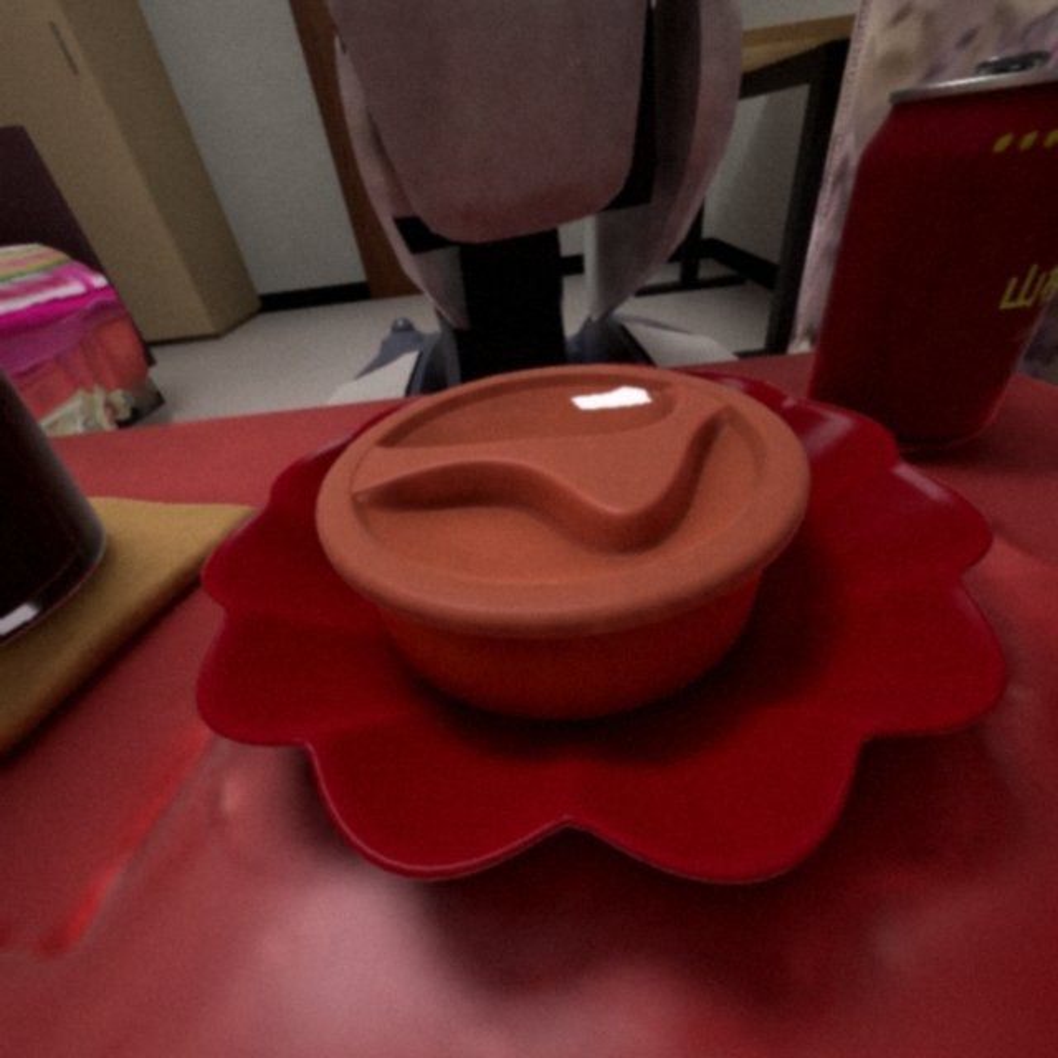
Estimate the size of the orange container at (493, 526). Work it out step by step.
Real size: about 9.7 cm
Edges: (320, 542), (788, 542)
Size in the image = 788 - 320 = 468 px
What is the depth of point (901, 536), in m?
0.126
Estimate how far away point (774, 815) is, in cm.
7.4
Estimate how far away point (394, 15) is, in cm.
24.4
